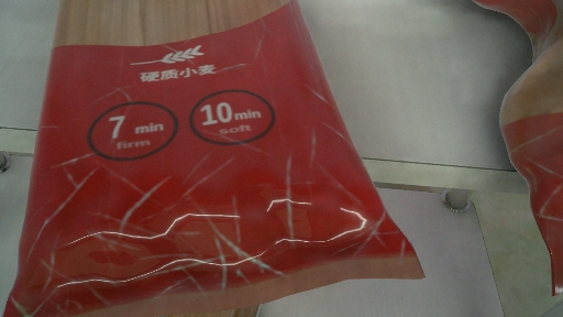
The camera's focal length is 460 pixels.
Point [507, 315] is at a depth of 49 centimetres.
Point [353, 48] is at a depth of 19 centimetres.
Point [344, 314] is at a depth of 39 centimetres.
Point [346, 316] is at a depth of 39 centimetres.
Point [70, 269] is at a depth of 10 centimetres.
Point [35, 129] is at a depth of 15 centimetres.
